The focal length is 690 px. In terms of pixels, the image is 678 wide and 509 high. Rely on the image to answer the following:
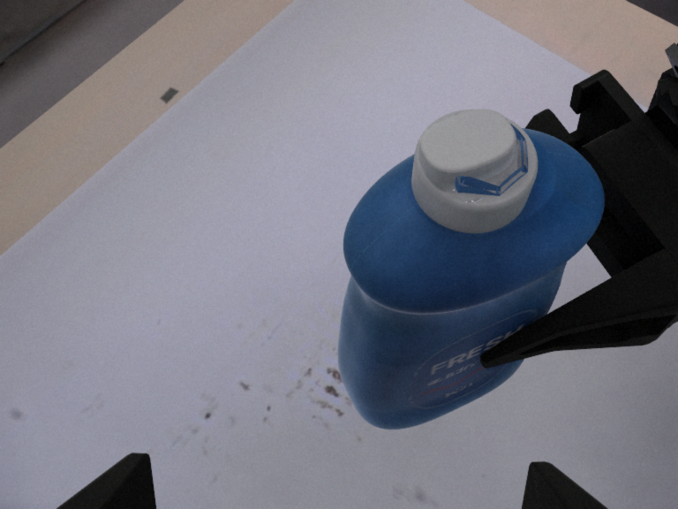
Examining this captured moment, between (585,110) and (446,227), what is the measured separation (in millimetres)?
138

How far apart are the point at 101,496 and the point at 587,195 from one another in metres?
0.168

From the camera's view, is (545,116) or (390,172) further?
(545,116)

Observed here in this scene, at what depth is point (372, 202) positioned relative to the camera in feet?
0.679

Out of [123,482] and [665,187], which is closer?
[123,482]

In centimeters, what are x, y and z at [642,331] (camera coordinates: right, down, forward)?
(12.5, 3.2, 28.2)

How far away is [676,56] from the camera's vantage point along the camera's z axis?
203mm

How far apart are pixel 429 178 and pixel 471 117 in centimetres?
2.0

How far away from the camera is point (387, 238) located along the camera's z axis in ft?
0.655

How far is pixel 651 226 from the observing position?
0.822 ft

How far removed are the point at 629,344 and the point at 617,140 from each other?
0.089 meters

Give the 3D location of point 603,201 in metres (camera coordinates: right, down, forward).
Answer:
(0.084, -0.017, 0.219)

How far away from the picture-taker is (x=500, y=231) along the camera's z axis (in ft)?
0.627

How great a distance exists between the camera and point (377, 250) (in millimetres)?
202

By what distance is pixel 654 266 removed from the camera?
0.806 feet

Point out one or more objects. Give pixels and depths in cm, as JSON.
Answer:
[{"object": "blue plastic bottle", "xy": [387, 365], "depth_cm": 25.2}]

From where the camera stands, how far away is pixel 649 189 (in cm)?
25.8

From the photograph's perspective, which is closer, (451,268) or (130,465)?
(130,465)
